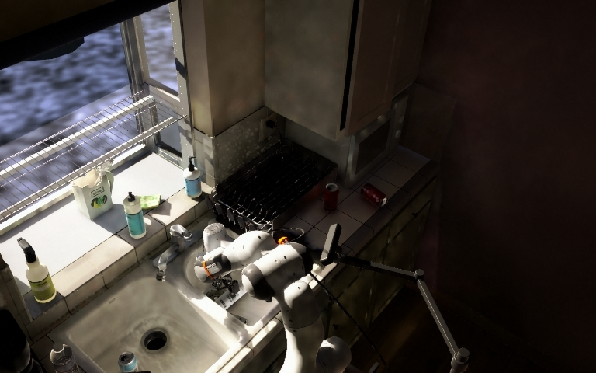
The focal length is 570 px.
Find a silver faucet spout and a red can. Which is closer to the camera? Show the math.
Silver faucet spout: pixel (178, 247), depth ~ 223.5 cm
Red can: pixel (378, 199), depth ~ 250.5 cm
Compare the depths: 223.5 < 250.5
Answer: silver faucet spout
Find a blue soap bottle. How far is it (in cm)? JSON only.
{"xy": [190, 179], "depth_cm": 234.1}
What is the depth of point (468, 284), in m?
3.101
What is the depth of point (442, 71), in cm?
253.7
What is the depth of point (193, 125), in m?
2.323
